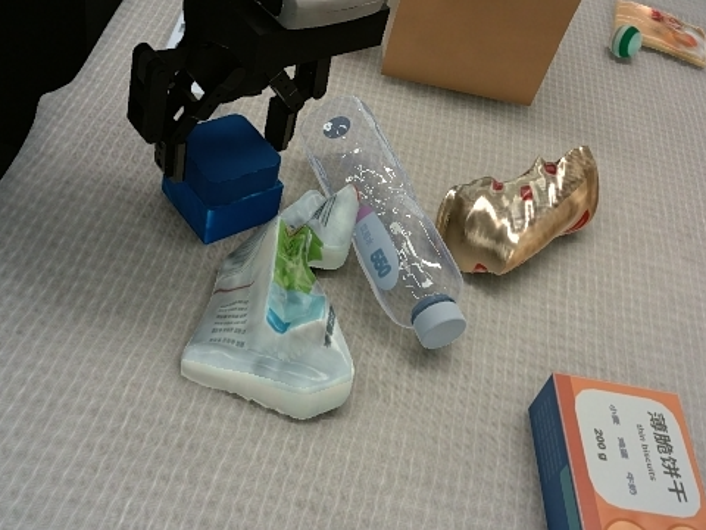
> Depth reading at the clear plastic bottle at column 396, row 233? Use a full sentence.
From the lens, the clear plastic bottle at column 396, row 233 is about 22.9in away.
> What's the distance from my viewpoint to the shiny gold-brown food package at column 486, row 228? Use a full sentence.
The shiny gold-brown food package at column 486, row 228 sits 24.8in from the camera.
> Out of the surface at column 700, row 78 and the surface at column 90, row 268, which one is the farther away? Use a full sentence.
Of the surface at column 700, row 78 and the surface at column 90, row 268, the one farther from the camera is the surface at column 700, row 78.
